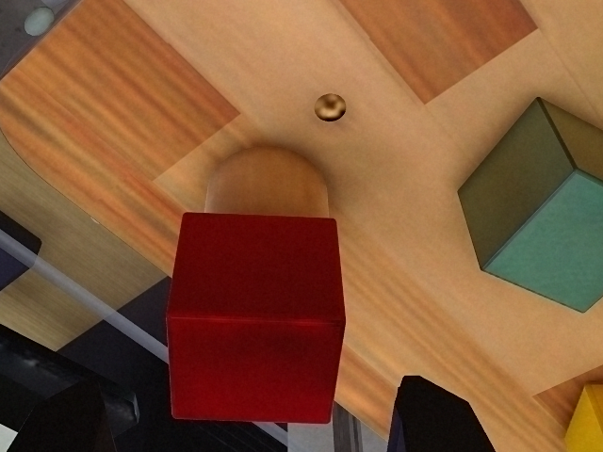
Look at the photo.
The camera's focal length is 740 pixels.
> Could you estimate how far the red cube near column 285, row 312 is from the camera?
12.5 cm, roughly.
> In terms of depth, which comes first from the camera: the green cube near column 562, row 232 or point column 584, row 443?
Looks like the green cube near column 562, row 232.
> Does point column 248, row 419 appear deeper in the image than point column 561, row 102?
No.
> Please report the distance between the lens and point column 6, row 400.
About 27.0 cm.
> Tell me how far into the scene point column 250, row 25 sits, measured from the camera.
The depth is 15.2 cm.
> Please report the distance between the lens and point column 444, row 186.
Depth: 18.0 cm.
